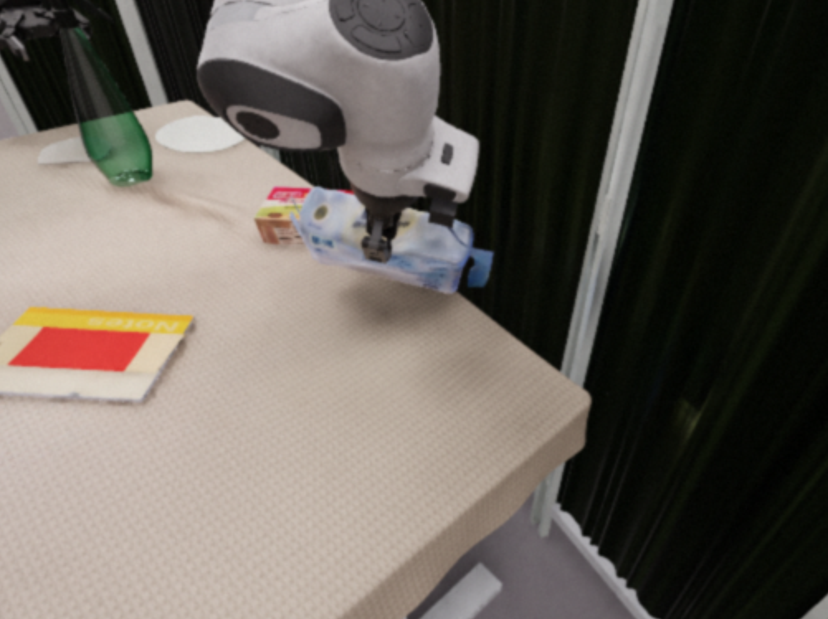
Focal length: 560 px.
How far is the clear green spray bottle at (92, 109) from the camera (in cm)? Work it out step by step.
Real size: about 8.2 cm
Endpoints: (76, 118), (123, 94)
Size in the image = sqrt((123 - 76)^2 + (118 - 94)^2) = 53 px
Distance = focal length * real size / size in the image = 560 * 8.2 / 53 = 86.6 cm
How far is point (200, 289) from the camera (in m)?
0.787
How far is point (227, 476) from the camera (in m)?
0.571
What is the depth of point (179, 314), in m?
0.746
